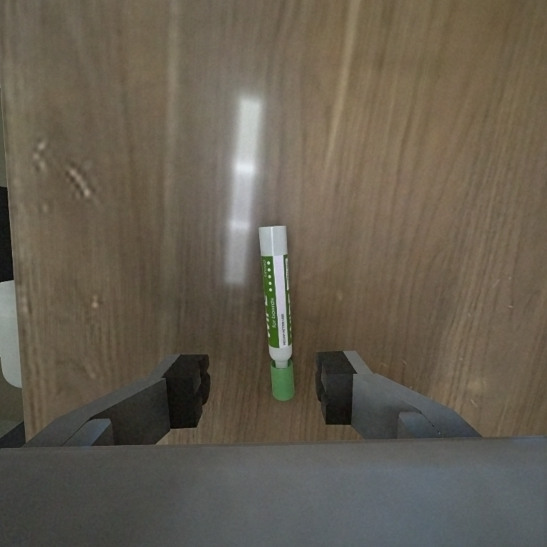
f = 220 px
### what depth is the green cap at (280, 393) at
I'd say 15.8 cm.

### Is the spot at pixel (376, 298) out past 7 cm from the camera? Answer yes or no.
yes

### Which has the larger distance to the camera, the spot at pixel (471, 408) or the spot at pixel (81, 133)?
It would be the spot at pixel (471, 408).

### How far is the spot at pixel (422, 201) from me, looking through this camera?
Roughly 15.4 cm.

